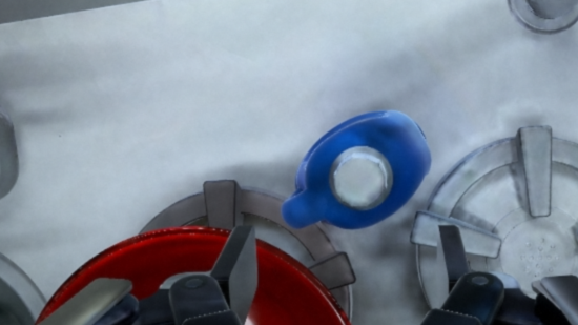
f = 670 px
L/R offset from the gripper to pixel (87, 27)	Left by 16 centimetres
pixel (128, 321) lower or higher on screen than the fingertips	Lower
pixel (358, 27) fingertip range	19 centimetres
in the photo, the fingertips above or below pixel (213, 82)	Below
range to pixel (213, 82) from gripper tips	19 centimetres
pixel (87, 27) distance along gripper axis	18 centimetres
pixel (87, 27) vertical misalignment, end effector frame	Up by 5 centimetres
